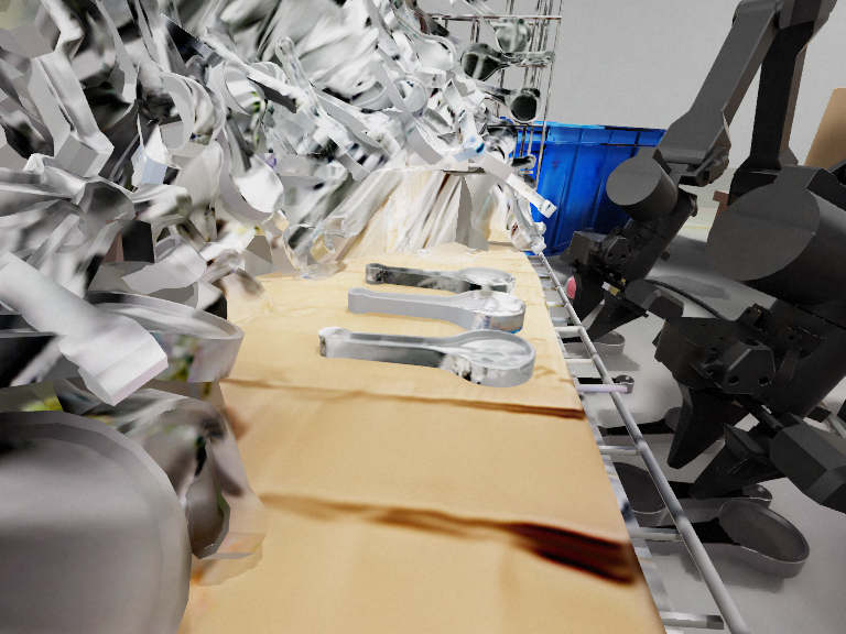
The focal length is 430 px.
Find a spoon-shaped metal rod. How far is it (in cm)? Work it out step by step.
Location: (484, 309)
Endpoints: (348, 303), (525, 312)
Apparent size = sqrt((525 - 348)**2 + (312 - 303)**2) = 177 px
Actual size ~ 14.0 cm
Distance from the camera = focal length * actual size / apparent size = 430 * 14.0 / 177 = 34.0 cm
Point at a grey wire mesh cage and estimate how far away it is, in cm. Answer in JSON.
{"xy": [715, 588], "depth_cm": 16.1}
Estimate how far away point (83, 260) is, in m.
0.152
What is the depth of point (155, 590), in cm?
9.0
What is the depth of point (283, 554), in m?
0.154
